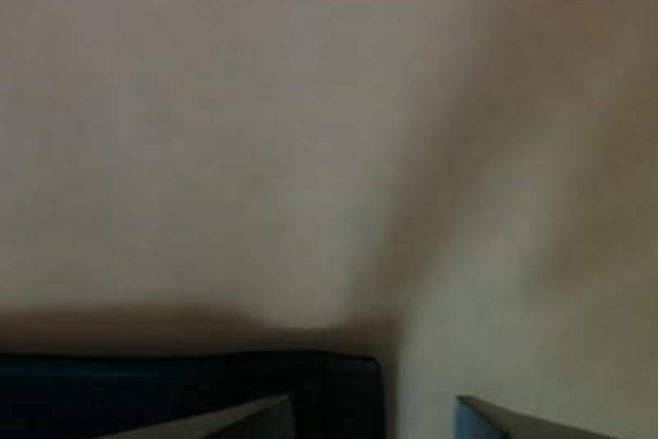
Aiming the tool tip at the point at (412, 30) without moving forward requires 0.011 m to the right and 0.106 m up.
